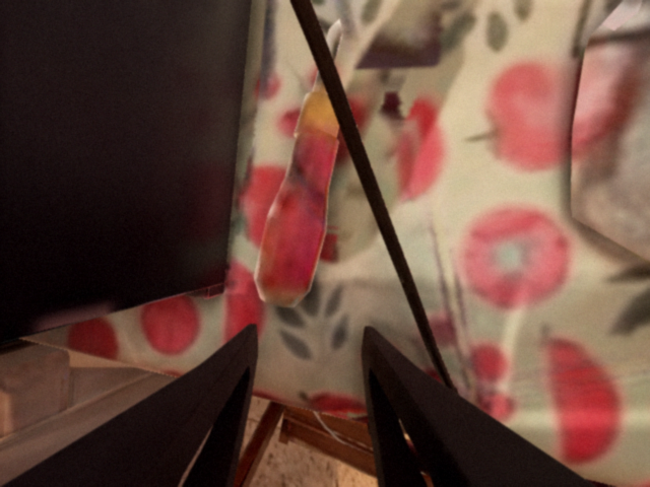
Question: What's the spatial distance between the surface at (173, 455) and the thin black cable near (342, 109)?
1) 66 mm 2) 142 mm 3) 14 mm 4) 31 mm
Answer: 1

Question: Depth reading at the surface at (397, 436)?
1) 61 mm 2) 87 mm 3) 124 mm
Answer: 2

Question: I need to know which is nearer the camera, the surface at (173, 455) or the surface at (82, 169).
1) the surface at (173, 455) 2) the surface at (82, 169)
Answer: 1

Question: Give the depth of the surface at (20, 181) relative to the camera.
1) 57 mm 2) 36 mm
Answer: 1

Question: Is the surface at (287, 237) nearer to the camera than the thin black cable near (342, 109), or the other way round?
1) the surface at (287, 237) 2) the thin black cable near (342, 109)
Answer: 2

